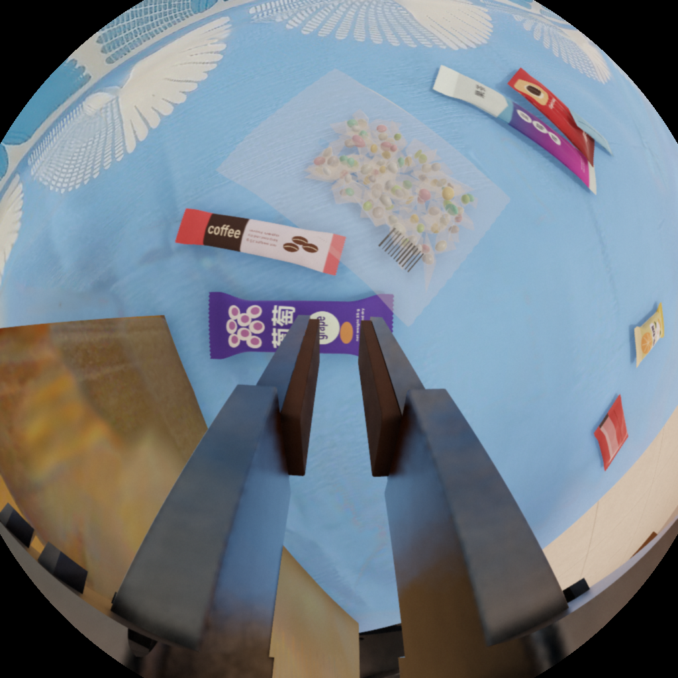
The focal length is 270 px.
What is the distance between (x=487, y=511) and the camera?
0.02m

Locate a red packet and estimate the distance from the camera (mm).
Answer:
[614, 435], 148 mm

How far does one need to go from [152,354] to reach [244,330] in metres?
0.05

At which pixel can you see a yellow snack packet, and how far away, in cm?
(643, 345), 13.7 cm

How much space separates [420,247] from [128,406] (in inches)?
6.09

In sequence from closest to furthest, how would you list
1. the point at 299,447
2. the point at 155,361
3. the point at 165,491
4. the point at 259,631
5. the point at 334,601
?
the point at 259,631 < the point at 299,447 < the point at 165,491 < the point at 155,361 < the point at 334,601

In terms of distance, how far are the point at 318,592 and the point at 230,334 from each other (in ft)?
0.67

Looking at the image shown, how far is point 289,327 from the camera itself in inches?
5.08

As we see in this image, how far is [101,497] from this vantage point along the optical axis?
55mm

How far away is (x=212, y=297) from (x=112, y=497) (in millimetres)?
108

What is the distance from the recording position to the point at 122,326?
0.10m

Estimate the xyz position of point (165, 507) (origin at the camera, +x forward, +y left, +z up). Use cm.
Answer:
(1.7, 1.5, -1.5)

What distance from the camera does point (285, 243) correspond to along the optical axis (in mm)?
132

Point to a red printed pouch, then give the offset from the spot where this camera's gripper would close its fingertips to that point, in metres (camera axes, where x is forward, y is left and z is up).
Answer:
[559, 128], offset (0.032, -0.179, 0.173)

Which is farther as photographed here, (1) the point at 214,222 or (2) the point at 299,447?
(1) the point at 214,222

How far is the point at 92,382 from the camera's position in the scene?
73mm

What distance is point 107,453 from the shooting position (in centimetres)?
6.7

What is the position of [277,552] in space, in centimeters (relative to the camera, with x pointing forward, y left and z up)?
(3.1, 0.9, -3.2)

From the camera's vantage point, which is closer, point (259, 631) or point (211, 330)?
point (259, 631)

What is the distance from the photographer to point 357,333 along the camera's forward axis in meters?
0.13
